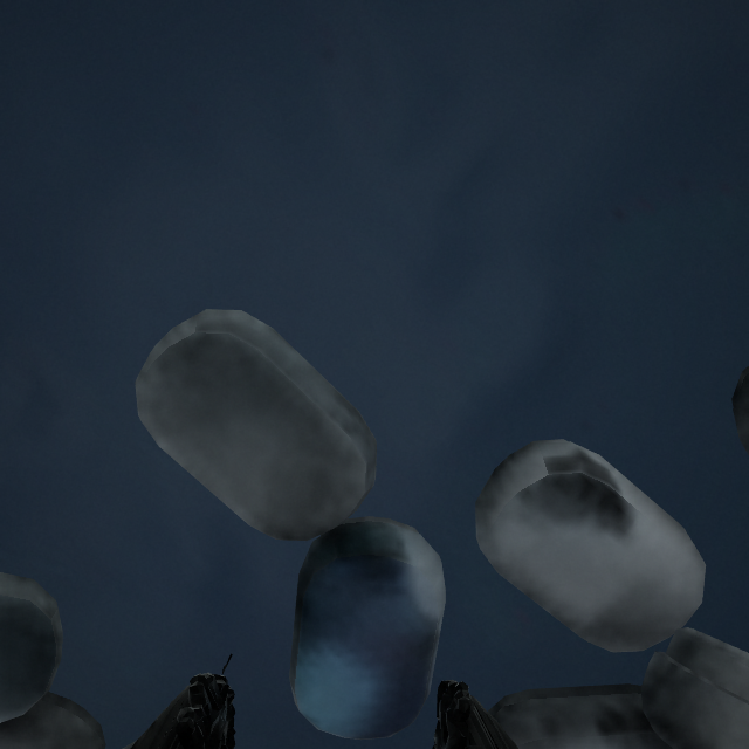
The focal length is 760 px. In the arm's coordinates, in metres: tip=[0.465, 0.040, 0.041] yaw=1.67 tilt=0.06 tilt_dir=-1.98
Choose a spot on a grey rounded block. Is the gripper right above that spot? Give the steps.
Grey rounded block: at (236, 390)
Spot straight below the gripper: (335, 680)
Gap right in the picture ≈ -0.015 m
Gap up in the picture ≈ 0.041 m
Picture right, in the arm's axes = (cos(yaw), sin(yaw)) = (cos(1.67), sin(1.67)) = (-0.099, 0.995)
Picture up, in the arm's axes = (-sin(yaw), cos(yaw)) = (-0.995, -0.099)
Move = gap right × picture right + gap up × picture up = -0.015 × (-0.099, 0.995) + 0.041 × (-0.995, -0.099) = (-0.039, -0.019) m
Goal = tip + move = (0.465, 0.040) + (-0.039, -0.019) = (0.426, 0.021) m
Length of the move = √((-0.039)² + (-0.019)²) = 0.043 m
Lined up (within 0.02 m)? 0.043 ≥ 0.02, so no
